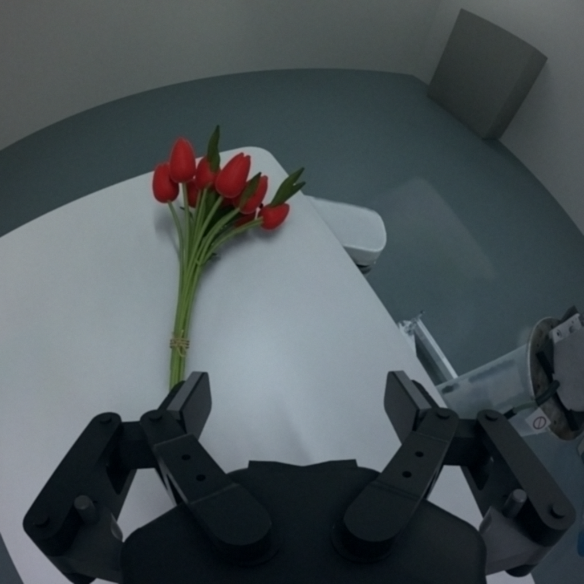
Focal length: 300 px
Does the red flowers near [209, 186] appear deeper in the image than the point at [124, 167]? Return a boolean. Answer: false
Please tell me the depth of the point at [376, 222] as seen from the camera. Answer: ~19.6 in
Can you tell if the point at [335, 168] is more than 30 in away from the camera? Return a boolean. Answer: true
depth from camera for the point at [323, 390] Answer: ~12.2 in
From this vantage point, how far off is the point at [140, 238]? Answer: ~14.6 in
